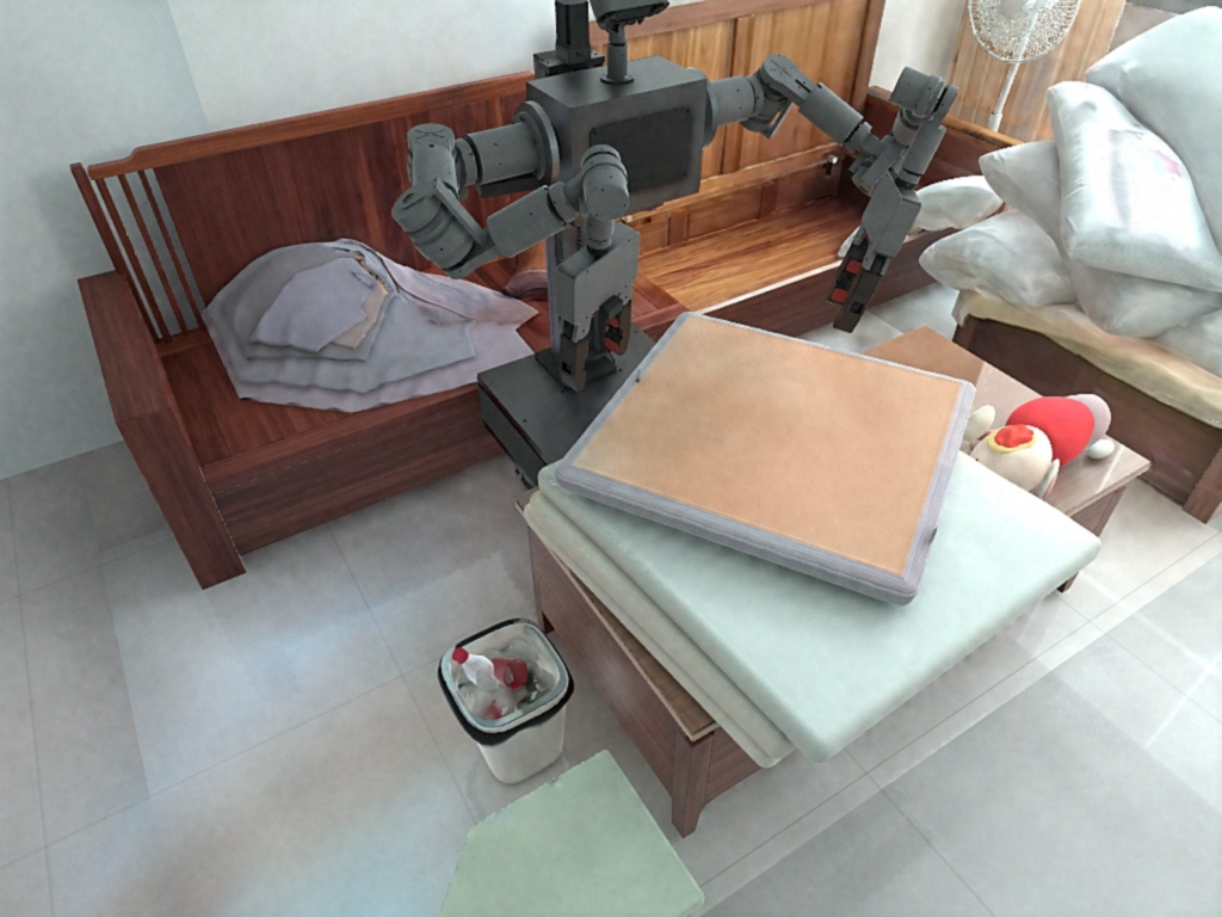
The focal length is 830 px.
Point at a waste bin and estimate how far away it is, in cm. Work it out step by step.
Pixel: (511, 665)
Endpoints: (477, 633), (551, 762)
Size in the image = √((551 − 477)² + (762 − 633)²) = 149 px
Actual size ≈ 34.5 cm
Distance = focal length × actual size / size in the image = 830 × 34.5 / 149 = 192.2 cm
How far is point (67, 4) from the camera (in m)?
2.06
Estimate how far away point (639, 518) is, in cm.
159.6
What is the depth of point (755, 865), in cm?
173.3
